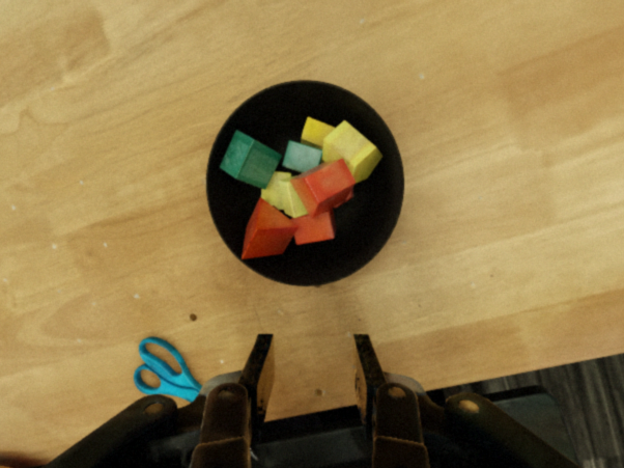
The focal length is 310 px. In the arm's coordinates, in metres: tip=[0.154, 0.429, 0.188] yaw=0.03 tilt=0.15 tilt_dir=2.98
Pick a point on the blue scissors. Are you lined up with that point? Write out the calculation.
Blue scissors: pixel (187, 389)
Going straight down, the gripper lands at: (339, 273)
Error right in the image ≈ -0.191 m
Error up in the image ≈ -0.168 m
Image right, in the arm's axes = (cos(yaw), sin(yaw)) = (cos(0.03), sin(0.03)) = (1.000, 0.030)
Image up, in the arm's axes = (-sin(yaw), cos(yaw)) = (-0.030, 1.000)
Move = error right × image right + error up × image up = -0.191 × (1.000, 0.030) + (-0.168) × (-0.030, 1.000) = (-0.186, -0.174) m
Goal = tip + move = (0.154, 0.429) + (-0.186, -0.174) = (-0.032, 0.255) m
Distance to move = √((-0.186)² + (-0.174)²) = 0.255 m
Lined up (within 0.02 m)? 0.255 ≥ 0.02, so no
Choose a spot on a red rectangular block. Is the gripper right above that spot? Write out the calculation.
Red rectangular block: pixel (325, 220)
Going straight down, the gripper lands at: (339, 273)
Error right in the image ≈ -0.015 m
Error up in the image ≈ 0.046 m
Image right, in the arm's axes = (cos(yaw), sin(yaw)) = (cos(0.03), sin(0.03)) = (1.000, 0.030)
Image up, in the arm's axes = (-sin(yaw), cos(yaw)) = (-0.030, 1.000)
Move = error right × image right + error up × image up = -0.015 × (1.000, 0.030) + 0.046 × (-0.030, 1.000) = (-0.016, 0.046) m
Goal = tip + move = (0.154, 0.429) + (-0.016, 0.046) = (0.138, 0.475) m
Distance to move = √((-0.016)² + 0.046²) = 0.049 m
Lined up (within 0.02 m)? 0.049 ≥ 0.02, so no
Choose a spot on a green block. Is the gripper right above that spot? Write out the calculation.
Green block: pixel (249, 161)
Going straight down, the gripper lands at: (339, 273)
Error right in the image ≈ -0.081 m
Error up in the image ≈ 0.099 m
Image right, in the arm's axes = (cos(yaw), sin(yaw)) = (cos(0.03), sin(0.03)) = (1.000, 0.030)
Image up, in the arm's axes = (-sin(yaw), cos(yaw)) = (-0.030, 1.000)
Move = error right × image right + error up × image up = -0.081 × (1.000, 0.030) + 0.099 × (-0.030, 1.000) = (-0.084, 0.097) m
Goal = tip + move = (0.154, 0.429) + (-0.084, 0.097) = (0.070, 0.526) m
Distance to move = √((-0.084)² + 0.097²) = 0.128 m
Lined up (within 0.02 m)? 0.128 ≥ 0.02, so no
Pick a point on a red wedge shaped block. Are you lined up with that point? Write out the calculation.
Red wedge shaped block: pixel (271, 232)
Going straight down, the gripper lands at: (339, 273)
Error right in the image ≈ -0.061 m
Error up in the image ≈ 0.037 m
Image right, in the arm's axes = (cos(yaw), sin(yaw)) = (cos(0.03), sin(0.03)) = (1.000, 0.030)
Image up, in the arm's axes = (-sin(yaw), cos(yaw)) = (-0.030, 1.000)
Move = error right × image right + error up × image up = -0.061 × (1.000, 0.030) + 0.037 × (-0.030, 1.000) = (-0.062, 0.035) m
Goal = tip + move = (0.154, 0.429) + (-0.062, 0.035) = (0.092, 0.464) m
Distance to move = √((-0.062)² + 0.035²) = 0.071 m
Lined up (within 0.02 m)? 0.071 ≥ 0.02, so no
